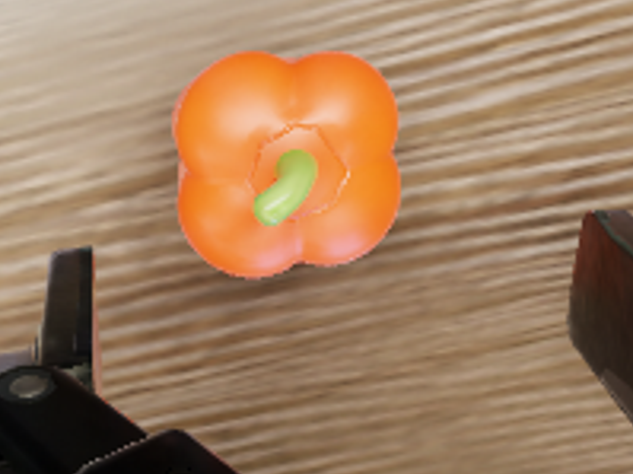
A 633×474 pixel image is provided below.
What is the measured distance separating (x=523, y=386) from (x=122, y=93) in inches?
4.97

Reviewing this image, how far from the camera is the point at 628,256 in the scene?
15.3 centimetres

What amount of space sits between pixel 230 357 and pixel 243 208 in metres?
0.07

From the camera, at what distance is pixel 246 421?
276 mm

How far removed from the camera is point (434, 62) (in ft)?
0.89

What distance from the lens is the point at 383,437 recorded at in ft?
0.93

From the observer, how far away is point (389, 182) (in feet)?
0.72

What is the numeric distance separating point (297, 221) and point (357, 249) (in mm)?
15

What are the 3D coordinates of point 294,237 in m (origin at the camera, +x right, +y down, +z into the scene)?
(-0.005, 0.000, 0.217)

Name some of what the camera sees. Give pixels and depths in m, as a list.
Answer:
- orange pepper [240, 132]: 0.208 m

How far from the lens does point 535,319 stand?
28.5 centimetres

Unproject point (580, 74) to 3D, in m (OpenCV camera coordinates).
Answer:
(0.063, -0.039, 0.278)

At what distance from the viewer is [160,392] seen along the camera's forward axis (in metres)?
0.27

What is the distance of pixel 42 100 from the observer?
257 mm

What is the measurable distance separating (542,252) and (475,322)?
0.02 m
